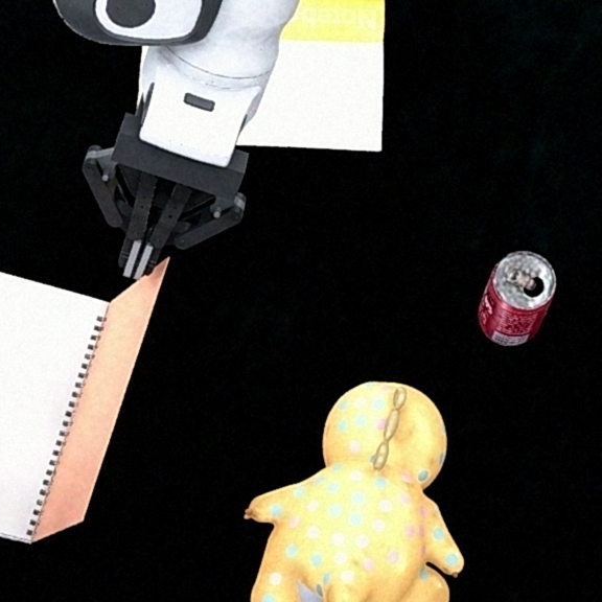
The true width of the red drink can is 5 centimeters.
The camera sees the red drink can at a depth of 156 centimeters.
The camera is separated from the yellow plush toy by 150 centimeters.
